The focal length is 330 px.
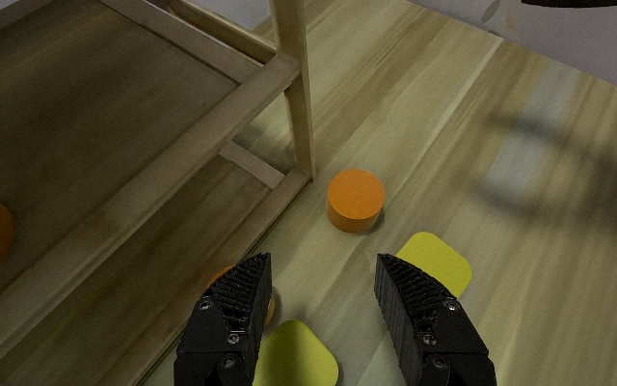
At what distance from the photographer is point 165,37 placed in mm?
232

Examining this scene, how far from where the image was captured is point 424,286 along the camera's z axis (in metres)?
0.158

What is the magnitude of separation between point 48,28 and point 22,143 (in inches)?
4.09

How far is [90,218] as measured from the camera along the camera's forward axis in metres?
0.166

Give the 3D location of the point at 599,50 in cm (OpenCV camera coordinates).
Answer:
(37.8, -18.5, 42.7)

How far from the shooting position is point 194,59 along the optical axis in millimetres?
224

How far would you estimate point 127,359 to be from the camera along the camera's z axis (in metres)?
0.253

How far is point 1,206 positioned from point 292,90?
18.2cm

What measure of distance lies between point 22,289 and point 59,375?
14.9cm

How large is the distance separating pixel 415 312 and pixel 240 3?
44.8cm

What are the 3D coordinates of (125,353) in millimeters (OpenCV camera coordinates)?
(-142, 125, 256)

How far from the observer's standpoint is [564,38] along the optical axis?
0.438m

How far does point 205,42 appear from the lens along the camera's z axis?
0.754ft

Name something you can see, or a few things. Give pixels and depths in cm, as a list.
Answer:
- orange round container [345, 228]: 30.5 cm

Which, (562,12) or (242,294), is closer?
(242,294)

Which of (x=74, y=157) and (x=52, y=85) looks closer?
(x=74, y=157)

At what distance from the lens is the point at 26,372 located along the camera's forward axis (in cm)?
24.9
